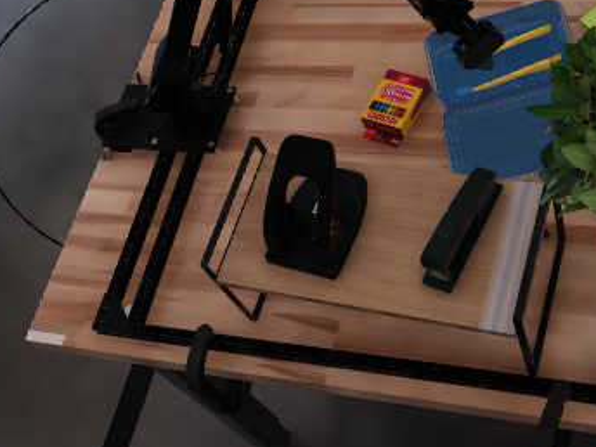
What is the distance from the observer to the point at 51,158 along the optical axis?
9.022 ft

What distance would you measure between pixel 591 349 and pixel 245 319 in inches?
18.89

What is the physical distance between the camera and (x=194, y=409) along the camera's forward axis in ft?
7.130

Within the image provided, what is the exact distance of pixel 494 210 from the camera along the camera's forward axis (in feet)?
3.498

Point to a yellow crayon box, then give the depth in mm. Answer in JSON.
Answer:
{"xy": [408, 103], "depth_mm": 1336}

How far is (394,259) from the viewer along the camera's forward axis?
1.078m

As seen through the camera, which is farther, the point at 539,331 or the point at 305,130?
the point at 305,130

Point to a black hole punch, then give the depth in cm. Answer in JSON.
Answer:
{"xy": [340, 193], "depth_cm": 113.2}

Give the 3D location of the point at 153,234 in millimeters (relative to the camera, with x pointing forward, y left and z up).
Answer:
(1406, 227, -18)

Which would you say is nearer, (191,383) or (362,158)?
(191,383)

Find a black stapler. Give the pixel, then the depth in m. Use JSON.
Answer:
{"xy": [454, 238], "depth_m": 1.003}

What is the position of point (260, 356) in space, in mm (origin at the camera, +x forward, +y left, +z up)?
(1233, 51, -184)

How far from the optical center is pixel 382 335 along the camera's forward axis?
3.927 feet

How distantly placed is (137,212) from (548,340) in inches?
26.15

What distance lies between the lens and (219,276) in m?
1.148

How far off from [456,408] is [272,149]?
51.4 cm

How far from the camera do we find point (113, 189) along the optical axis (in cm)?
147.9

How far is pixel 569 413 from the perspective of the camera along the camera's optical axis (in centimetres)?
106.7

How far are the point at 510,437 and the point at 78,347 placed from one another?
0.998 meters

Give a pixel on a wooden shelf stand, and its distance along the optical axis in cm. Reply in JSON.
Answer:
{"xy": [499, 267], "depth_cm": 102.8}
